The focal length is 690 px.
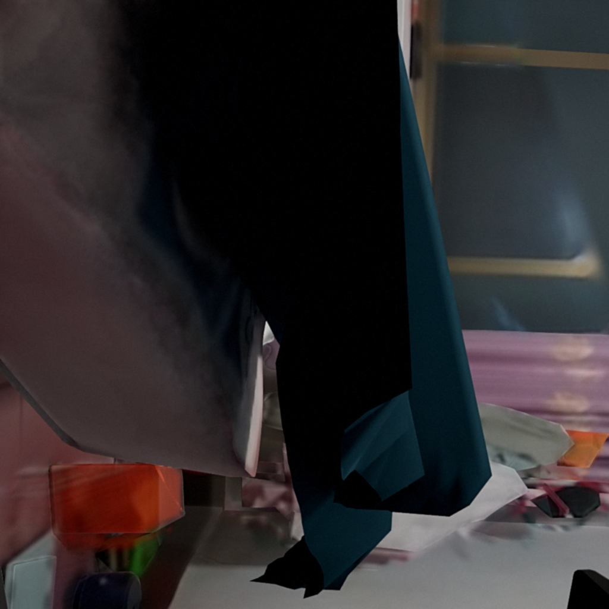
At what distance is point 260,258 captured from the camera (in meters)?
0.264

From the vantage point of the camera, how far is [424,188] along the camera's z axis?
27.7 cm

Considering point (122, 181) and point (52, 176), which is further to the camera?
point (122, 181)

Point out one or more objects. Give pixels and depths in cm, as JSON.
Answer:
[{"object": "orange box", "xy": [143, 508], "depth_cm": 171.9}, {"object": "teal garment", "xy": [384, 400], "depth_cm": 14.8}]

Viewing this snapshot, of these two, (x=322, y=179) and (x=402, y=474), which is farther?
(x=402, y=474)

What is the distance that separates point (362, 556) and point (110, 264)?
170mm

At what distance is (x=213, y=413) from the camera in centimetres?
29.7

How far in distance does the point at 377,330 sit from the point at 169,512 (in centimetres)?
181.8

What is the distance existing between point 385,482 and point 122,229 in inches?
4.14

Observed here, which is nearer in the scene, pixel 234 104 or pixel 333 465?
pixel 234 104

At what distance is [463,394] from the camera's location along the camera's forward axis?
25.9 centimetres

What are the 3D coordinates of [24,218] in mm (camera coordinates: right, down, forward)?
(-78, -24, 193)

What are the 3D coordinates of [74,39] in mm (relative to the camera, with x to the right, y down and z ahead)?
(-61, -70, 183)

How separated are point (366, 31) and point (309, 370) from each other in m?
0.109

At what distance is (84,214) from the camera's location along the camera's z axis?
190mm

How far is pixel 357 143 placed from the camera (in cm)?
16.8

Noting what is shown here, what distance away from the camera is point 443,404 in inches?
9.91

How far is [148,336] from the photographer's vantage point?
244 mm
